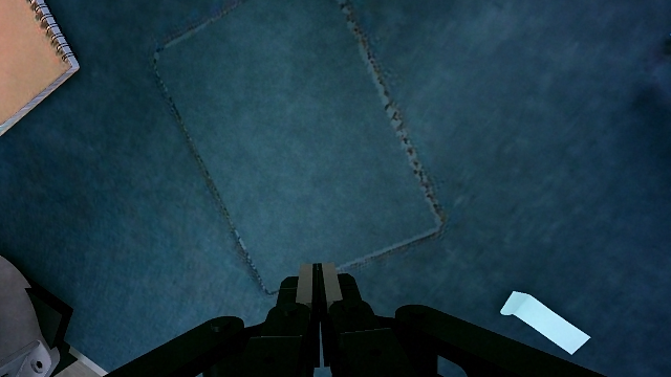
What lateral offset separates point 67,325 from the gripper's fingertips? I need it in cm.
left: 25.2
How far is point 35,359 from my fingertips? I need it in cm. Leave out the unit.
41.4
Determine the lateral and vertical displacement of the end effector required to align it with point 16,97 in the end effector's frame. I need it in cm.
left: 26.7 and up: 8.9
Along the tool's pointing axis, how far past the tip is point 16,97? I need it in cm. Leave out the unit.
23.3
How far is point 67,325 in front of your fingers, counting only the gripper's forward direction? I need it in cm. Leave out the unit.
24.2
Vertical misalignment, gripper frame, to point 67,325: how much and which way? I need it in cm.
down: 13.8
